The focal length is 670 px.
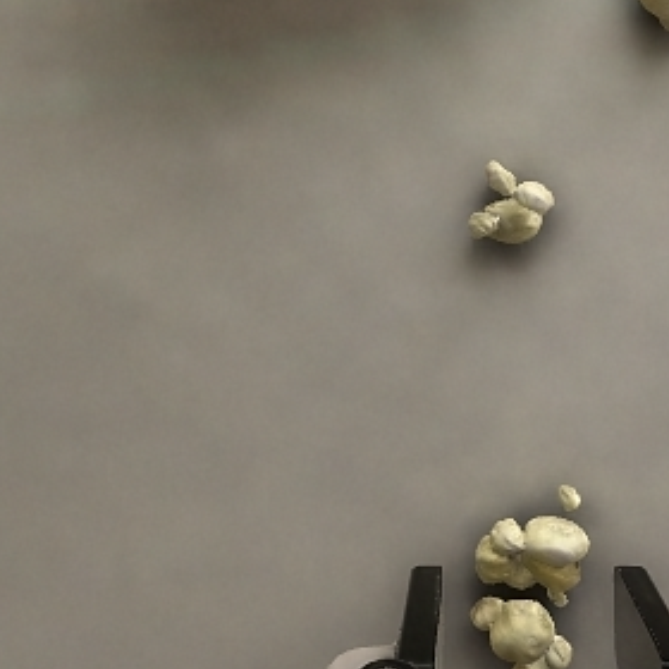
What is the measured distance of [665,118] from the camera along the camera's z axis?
0.513 feet

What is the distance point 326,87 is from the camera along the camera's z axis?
17.3 centimetres

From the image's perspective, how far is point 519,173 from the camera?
166mm

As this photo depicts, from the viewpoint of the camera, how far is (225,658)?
0.645 feet

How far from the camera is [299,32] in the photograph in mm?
172

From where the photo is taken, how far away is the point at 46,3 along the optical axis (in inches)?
7.27

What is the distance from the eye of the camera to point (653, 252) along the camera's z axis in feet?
0.531

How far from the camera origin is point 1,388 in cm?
20.0

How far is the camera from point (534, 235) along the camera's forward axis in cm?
16.2
